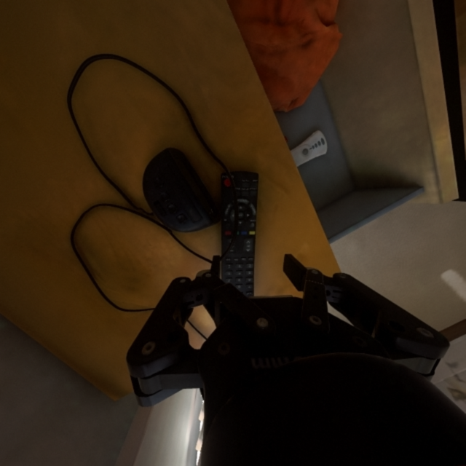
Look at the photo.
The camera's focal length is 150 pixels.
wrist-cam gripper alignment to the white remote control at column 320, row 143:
Right: 8.5 inches and up: 7.7 inches
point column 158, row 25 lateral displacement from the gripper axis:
Left: 3.8 inches
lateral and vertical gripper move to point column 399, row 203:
Right: 13.0 inches and up: 2.1 inches
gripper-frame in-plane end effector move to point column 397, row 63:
Right: 10.3 inches and up: 11.1 inches
